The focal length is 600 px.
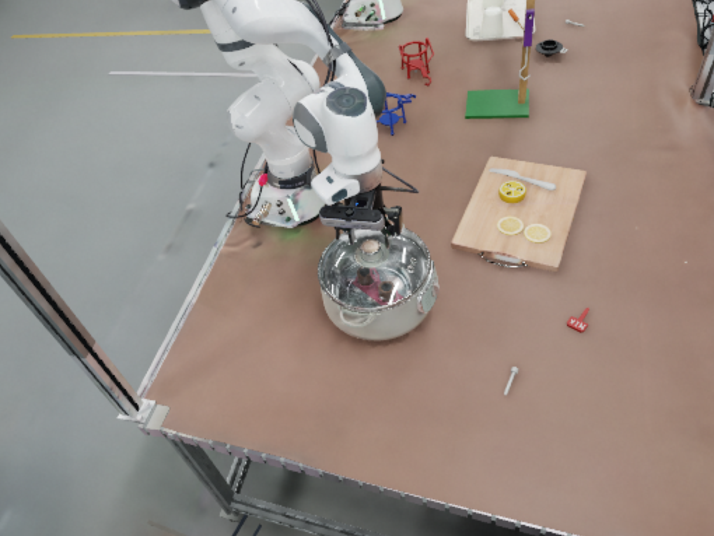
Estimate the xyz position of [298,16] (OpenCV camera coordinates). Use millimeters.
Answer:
(-106, -456, 1054)

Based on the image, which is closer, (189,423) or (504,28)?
(189,423)

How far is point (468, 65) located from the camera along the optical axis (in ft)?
6.481

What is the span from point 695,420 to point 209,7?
4.015ft

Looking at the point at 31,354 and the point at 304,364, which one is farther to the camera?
the point at 31,354

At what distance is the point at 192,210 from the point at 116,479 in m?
1.295

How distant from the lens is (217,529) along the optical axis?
184.2cm

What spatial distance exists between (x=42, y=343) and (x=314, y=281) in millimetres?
1549

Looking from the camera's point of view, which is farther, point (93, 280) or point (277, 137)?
point (93, 280)

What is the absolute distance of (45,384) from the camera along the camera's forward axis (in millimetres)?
2256

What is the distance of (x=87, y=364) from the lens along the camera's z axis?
109.7 centimetres

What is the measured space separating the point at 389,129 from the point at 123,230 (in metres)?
1.578

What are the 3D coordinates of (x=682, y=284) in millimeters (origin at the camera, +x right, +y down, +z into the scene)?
(677, 32, 1340)

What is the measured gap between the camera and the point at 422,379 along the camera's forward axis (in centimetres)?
126.0

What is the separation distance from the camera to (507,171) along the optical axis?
1.595m

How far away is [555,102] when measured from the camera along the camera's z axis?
1789mm

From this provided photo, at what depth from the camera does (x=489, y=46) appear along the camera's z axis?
6.653 feet

